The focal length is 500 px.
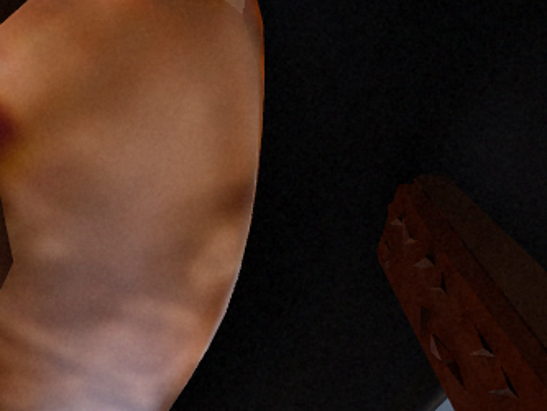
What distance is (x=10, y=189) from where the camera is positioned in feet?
0.186

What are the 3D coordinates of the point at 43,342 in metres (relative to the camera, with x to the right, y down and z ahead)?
(-0.035, 0.021, 0.071)

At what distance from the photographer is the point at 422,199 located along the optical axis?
2.57 inches

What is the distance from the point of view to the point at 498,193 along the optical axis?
77 mm

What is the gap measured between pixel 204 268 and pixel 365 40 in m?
0.038

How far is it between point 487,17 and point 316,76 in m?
0.020

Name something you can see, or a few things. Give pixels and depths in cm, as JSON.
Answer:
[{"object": "tan oval food", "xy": [89, 133], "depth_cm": 5.6}]

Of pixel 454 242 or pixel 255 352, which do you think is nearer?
pixel 454 242

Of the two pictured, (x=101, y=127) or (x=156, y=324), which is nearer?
(x=101, y=127)

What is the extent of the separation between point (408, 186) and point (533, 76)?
0.019 metres

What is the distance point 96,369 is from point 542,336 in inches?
2.38

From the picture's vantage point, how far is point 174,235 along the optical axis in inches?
2.69

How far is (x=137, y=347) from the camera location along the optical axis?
0.254 feet

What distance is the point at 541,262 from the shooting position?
0.083 m

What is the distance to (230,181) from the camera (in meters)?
0.067

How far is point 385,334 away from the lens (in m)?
0.092

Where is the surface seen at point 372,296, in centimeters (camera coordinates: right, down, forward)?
(1.6, 1.5, 8.8)
